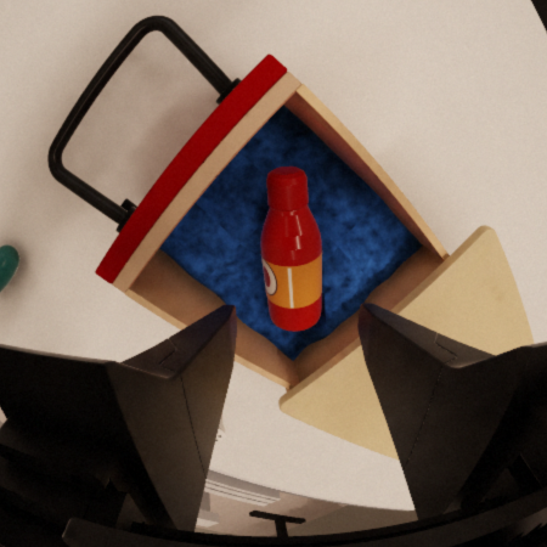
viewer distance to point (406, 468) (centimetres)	6.9
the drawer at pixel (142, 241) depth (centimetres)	11.7
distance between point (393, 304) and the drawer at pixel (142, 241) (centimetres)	11.9
